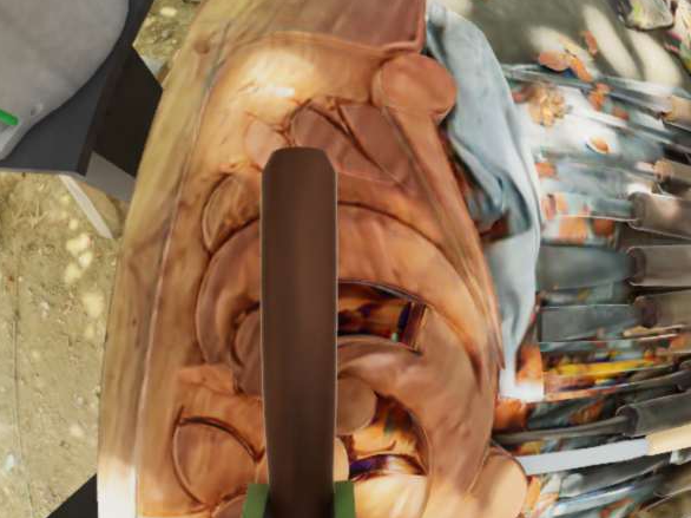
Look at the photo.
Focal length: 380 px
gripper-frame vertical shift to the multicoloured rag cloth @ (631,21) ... 336 mm up
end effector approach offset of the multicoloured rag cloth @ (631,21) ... 68 mm
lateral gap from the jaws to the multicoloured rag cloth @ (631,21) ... 290 mm to the right
